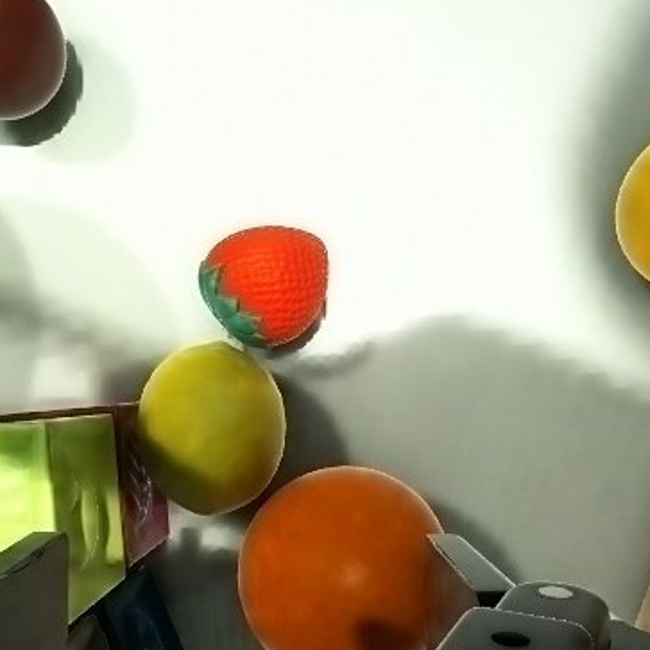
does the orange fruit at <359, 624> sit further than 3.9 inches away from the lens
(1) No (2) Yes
2
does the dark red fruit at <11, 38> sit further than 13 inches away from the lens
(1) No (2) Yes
1
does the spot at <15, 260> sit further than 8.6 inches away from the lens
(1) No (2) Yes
2
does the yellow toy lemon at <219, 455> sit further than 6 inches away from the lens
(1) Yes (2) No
1
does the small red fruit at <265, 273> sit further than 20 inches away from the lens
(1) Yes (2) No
2
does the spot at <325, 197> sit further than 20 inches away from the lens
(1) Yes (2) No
2
